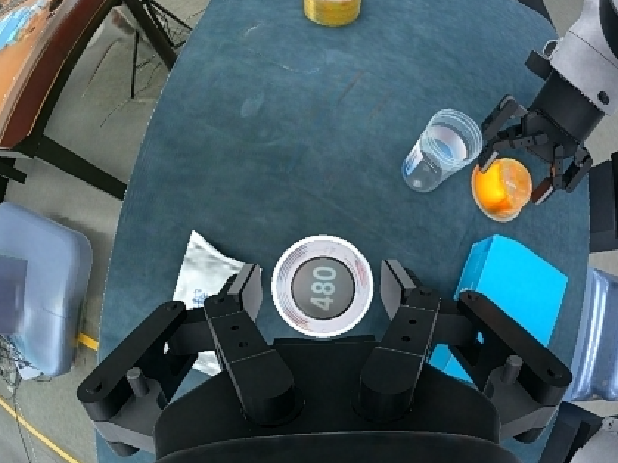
How much distance separates the camera from the orange jelly near column 490, row 190 (cm)?
32.7
What's the distance from my viewpoint to the spot at pixel column 326, row 71 (cm)?
38.8
How far is the spot at pixel column 65, row 151 from me, looking through this camera (cm)?
69.2
Report the depth value at the table near column 42, row 62. In cm, please.
47.1
Is the separation between the clear jar near column 446, row 129 and the camera under 20 cm? (yes/no)
No.
Identify whichever of the spot at pixel column 459, row 50 and the spot at pixel column 534, row 56 lies farther from the camera.
spot at pixel column 459, row 50
